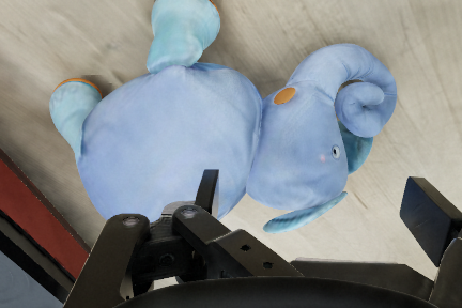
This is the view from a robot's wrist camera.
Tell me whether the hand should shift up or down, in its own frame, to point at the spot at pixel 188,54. up
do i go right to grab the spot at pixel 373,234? Yes.
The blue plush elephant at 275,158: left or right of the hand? left
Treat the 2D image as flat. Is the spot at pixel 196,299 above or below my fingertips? Below.
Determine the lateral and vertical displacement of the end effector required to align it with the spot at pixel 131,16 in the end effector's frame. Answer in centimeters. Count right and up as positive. [-11.8, 7.5]
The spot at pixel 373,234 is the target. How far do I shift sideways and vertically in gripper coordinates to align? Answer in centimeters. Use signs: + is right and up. [14.3, -19.7]
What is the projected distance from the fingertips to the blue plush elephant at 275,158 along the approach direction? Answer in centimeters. 5.3
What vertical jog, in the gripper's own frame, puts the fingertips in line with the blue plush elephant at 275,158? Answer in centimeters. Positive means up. -1.2
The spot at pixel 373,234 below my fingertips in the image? Yes.
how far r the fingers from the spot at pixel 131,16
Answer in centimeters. 18.2
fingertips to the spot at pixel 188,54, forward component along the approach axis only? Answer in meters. 0.055
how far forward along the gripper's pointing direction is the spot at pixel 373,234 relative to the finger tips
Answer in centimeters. 23.6
